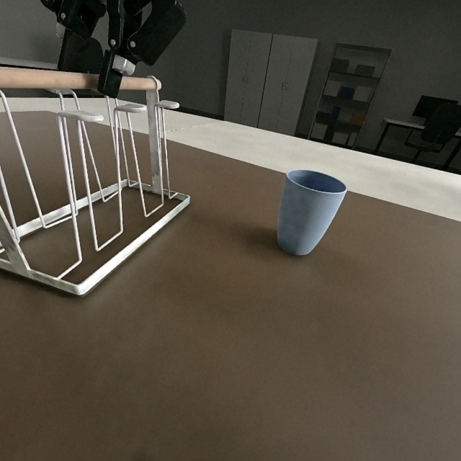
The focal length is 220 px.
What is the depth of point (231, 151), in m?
0.73
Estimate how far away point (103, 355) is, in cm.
17.8
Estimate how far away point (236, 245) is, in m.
0.32
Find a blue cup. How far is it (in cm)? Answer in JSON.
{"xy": [312, 194], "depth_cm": 25.8}
